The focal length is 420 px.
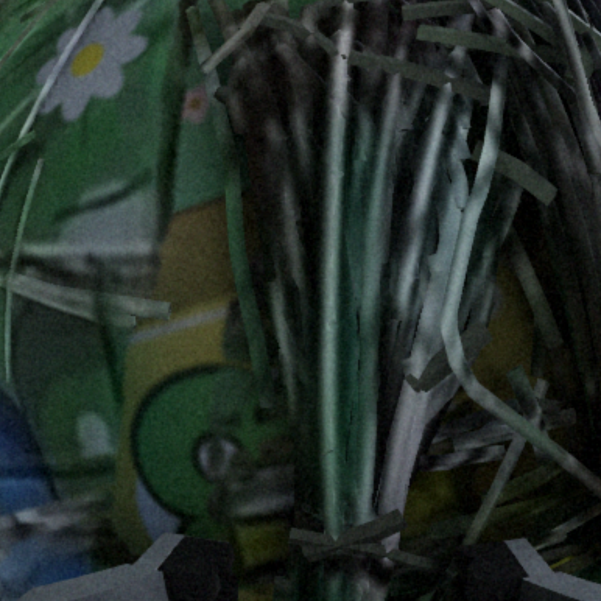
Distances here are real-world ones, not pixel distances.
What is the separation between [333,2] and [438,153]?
47 mm

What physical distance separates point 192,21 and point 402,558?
0.14 metres

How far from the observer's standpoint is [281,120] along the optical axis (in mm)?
85

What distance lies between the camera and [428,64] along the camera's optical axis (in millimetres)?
79

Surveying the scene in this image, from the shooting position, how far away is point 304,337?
0.274ft

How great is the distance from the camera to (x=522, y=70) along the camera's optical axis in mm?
72

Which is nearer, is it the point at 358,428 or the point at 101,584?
the point at 101,584

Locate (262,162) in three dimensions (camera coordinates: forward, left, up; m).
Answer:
(0.087, 0.009, 0.029)

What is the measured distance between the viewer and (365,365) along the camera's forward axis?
0.248ft

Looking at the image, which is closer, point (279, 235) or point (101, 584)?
point (101, 584)

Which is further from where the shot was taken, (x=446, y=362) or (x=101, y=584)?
(x=446, y=362)

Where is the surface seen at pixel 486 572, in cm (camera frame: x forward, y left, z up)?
(5.7, -3.0, -4.8)

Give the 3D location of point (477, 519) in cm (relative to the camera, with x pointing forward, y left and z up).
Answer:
(7.8, -3.7, -4.9)

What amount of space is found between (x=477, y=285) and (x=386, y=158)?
3.2cm

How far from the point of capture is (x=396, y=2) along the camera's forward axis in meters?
0.08

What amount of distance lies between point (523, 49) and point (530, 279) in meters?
0.05

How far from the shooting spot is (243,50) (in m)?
0.09

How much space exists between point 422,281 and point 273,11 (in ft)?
0.25

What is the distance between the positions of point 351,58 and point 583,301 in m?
0.07

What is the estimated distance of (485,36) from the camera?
6.5cm

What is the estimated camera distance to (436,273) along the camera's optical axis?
7.7 centimetres
